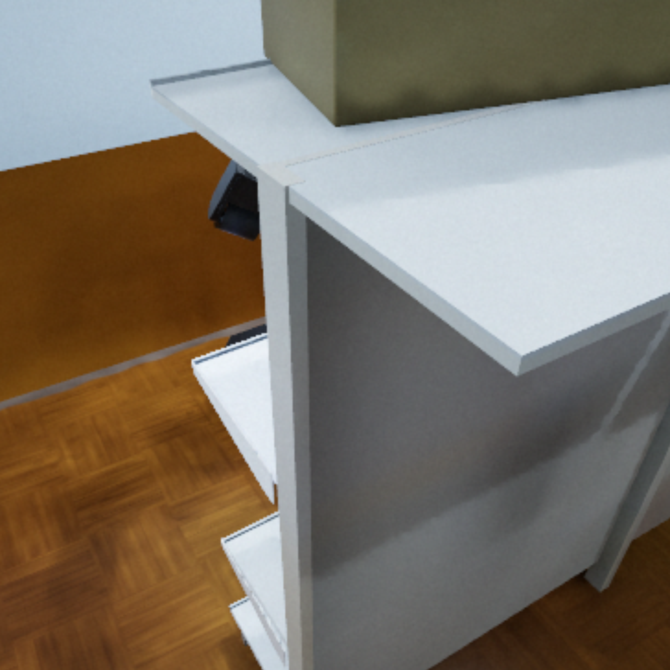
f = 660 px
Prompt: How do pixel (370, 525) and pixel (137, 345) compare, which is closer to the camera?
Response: Pixel (370, 525)

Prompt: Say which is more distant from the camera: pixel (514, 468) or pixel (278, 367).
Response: Pixel (514, 468)

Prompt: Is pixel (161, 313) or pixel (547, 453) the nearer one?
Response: Pixel (547, 453)

